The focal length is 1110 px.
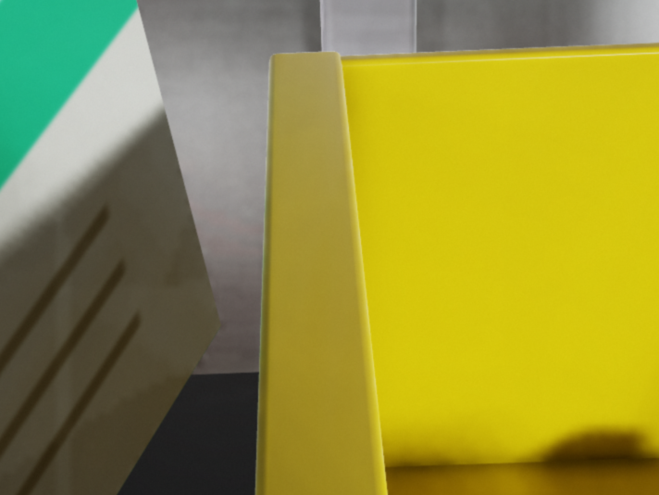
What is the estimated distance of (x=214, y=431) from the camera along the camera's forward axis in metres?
0.303

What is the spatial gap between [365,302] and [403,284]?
69 mm

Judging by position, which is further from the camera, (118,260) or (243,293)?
(243,293)

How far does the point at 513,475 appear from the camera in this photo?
190mm

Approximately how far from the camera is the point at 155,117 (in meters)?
0.155

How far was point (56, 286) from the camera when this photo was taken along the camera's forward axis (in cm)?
14.5

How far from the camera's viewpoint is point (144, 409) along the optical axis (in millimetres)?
161

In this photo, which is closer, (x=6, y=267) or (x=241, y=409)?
(x=6, y=267)

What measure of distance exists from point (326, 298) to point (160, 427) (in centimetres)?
21.1

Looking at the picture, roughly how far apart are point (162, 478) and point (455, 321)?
13.4cm

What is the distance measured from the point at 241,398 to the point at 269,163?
198mm

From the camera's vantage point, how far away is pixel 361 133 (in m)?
0.158

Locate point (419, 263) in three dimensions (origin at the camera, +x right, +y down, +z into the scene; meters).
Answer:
(0.014, 0.002, 0.170)

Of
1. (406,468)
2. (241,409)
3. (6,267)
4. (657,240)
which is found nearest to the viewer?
(6,267)

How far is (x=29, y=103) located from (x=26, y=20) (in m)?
0.010

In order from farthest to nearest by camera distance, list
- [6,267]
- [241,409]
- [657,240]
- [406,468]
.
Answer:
[241,409], [406,468], [657,240], [6,267]

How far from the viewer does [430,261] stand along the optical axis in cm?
17.0

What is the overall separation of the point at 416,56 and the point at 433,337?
0.048 metres

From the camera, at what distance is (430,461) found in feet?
0.631

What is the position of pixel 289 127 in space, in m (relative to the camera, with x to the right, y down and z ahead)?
(-0.005, -0.014, 0.135)

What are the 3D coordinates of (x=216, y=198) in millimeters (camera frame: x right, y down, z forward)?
(-32, -14, 315)

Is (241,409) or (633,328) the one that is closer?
(633,328)

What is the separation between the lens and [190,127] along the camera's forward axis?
30.5cm
